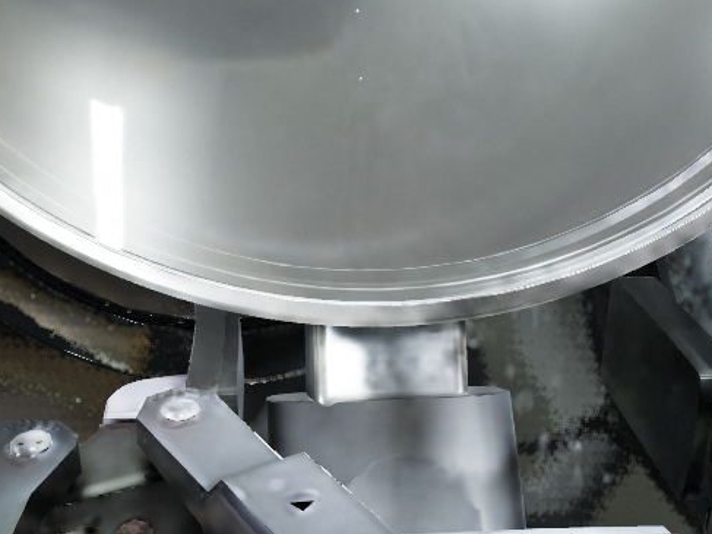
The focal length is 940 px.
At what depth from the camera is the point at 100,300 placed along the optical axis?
231 millimetres

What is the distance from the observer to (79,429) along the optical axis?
0.226m

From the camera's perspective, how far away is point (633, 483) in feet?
0.802

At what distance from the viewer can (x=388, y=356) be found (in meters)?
0.150

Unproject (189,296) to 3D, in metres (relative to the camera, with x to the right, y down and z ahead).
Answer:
(-0.024, 0.004, 0.132)

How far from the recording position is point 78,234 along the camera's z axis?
130 millimetres

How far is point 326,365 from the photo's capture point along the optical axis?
0.480ft

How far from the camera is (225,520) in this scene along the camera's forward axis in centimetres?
9.7

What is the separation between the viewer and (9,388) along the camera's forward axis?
22.4 centimetres

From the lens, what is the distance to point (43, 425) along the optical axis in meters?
0.115
